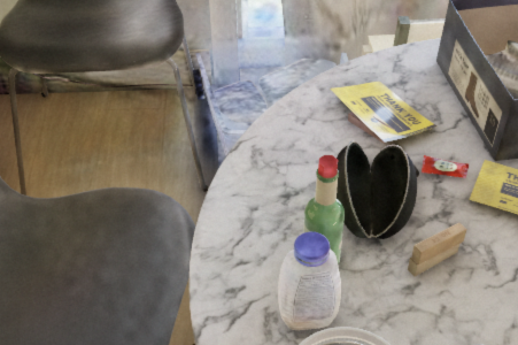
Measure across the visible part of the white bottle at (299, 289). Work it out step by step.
Actual size: about 7.2 cm
Endpoints: (277, 289), (341, 289)
Size in the image = 341 - 277 = 64 px
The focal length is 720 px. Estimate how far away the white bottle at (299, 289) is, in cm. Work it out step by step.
Depth = focal length * actual size / size in the image = 720 * 7.2 / 64 = 81.0 cm
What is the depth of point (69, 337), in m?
1.20
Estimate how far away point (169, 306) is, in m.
1.26
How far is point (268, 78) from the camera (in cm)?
230.3
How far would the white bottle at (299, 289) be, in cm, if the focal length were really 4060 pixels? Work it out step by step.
Depth = focal length * actual size / size in the image = 4060 * 7.2 / 64 = 456.8 cm
